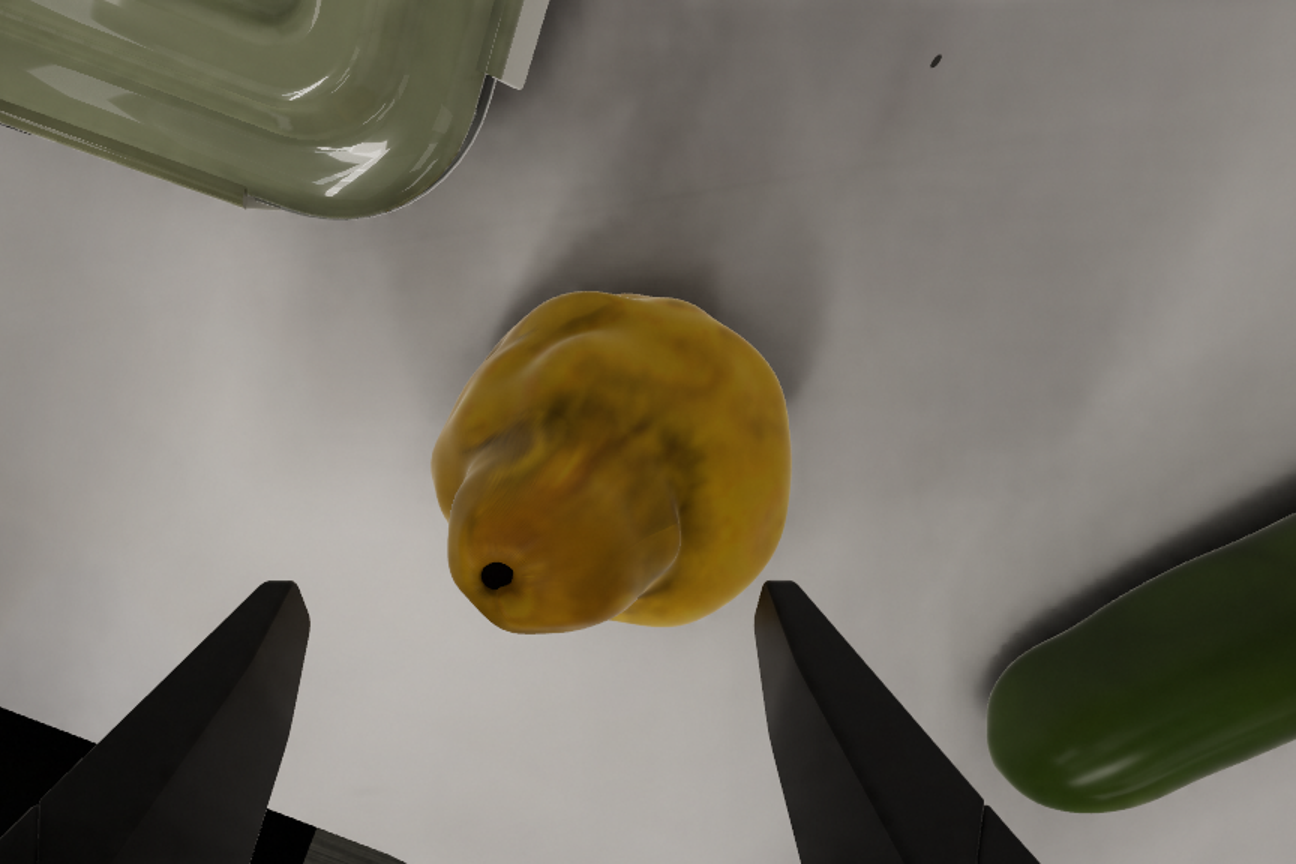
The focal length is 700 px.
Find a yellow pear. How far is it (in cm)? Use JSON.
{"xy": [549, 450], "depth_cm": 10.3}
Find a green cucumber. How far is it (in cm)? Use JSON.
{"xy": [1098, 696], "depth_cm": 17.1}
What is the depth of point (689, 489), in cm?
11.7
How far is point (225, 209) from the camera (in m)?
0.16
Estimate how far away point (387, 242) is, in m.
0.16
